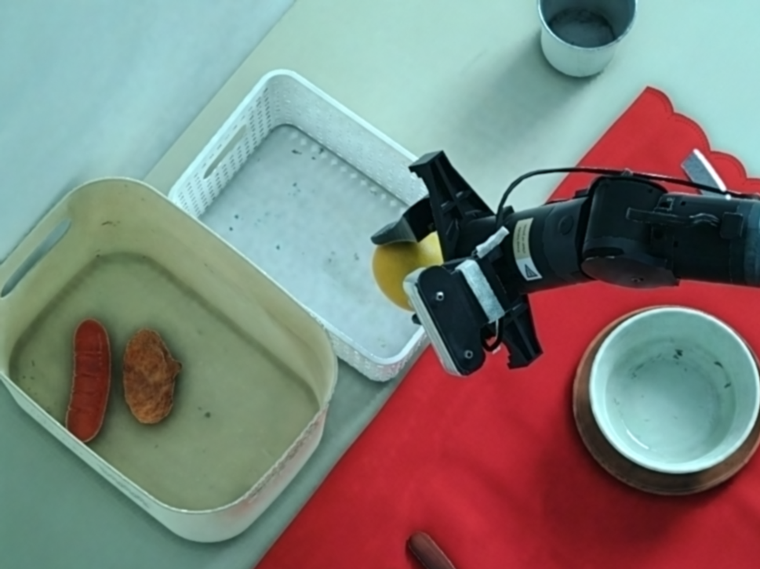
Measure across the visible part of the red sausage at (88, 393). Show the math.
Real size ≈ 9.4 cm
Edges: (84, 441), (95, 320)
Size in pixels = √((95 - 84)² + (441 - 320)²) = 121 px
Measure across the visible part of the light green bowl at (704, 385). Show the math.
Real size ≈ 12.8 cm
Edges: (675, 308), (675, 473)
Size in pixels = 473 - 308 = 165 px
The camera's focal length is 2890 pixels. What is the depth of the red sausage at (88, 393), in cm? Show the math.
Depth = focal length × real size / size in pixels = 2890 × 9.4 / 121 = 224.5 cm
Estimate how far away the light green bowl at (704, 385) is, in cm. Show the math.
Depth = focal length × real size / size in pixels = 2890 × 12.8 / 165 = 224.2 cm
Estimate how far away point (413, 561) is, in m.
2.16
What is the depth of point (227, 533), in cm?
213.6
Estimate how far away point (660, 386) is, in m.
2.20
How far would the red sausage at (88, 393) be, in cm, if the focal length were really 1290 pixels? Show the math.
Depth = focal length × real size / size in pixels = 1290 × 9.4 / 121 = 100.2 cm
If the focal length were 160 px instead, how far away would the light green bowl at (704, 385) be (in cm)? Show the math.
Depth = focal length × real size / size in pixels = 160 × 12.8 / 165 = 12.4 cm
